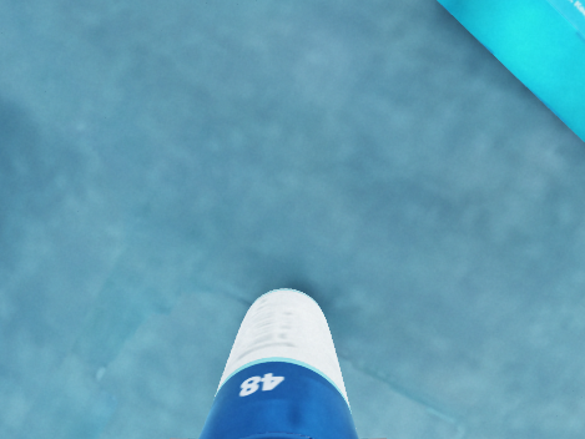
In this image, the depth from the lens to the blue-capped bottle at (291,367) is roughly 0.112 metres.
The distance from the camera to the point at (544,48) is 0.185 metres.
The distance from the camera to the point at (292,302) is 0.183 metres.
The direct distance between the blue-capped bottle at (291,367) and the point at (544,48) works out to 0.192 metres.
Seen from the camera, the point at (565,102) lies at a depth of 0.204 metres.
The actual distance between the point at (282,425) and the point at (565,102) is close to 0.221 metres.
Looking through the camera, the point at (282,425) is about 0.084 metres away.
